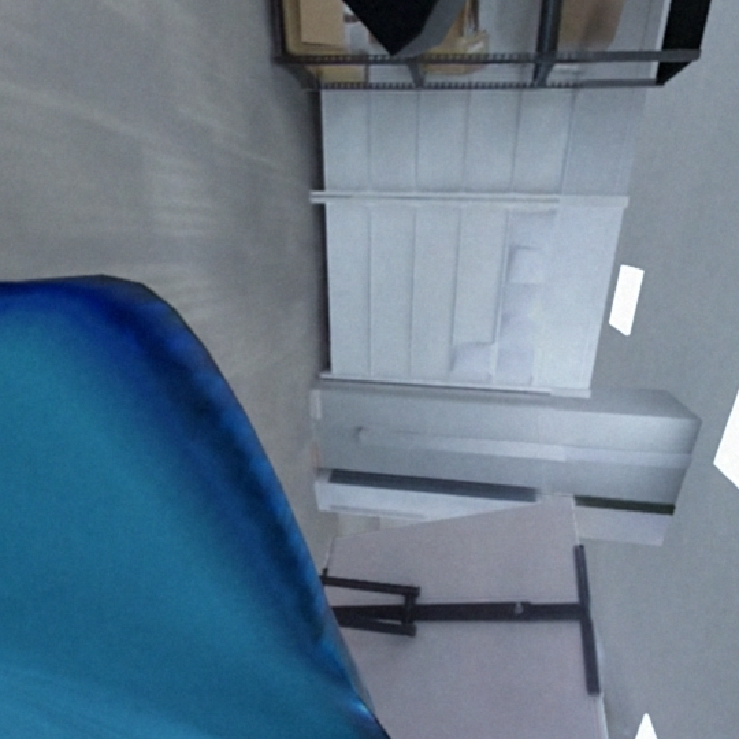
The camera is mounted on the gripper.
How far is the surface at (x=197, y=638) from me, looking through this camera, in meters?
0.083
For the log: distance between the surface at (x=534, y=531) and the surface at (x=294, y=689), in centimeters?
89.0
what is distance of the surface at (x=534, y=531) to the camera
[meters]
0.852
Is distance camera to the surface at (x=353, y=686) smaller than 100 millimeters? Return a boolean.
true
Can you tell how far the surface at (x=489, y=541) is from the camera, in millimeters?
901
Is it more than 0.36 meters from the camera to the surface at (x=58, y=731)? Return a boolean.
false
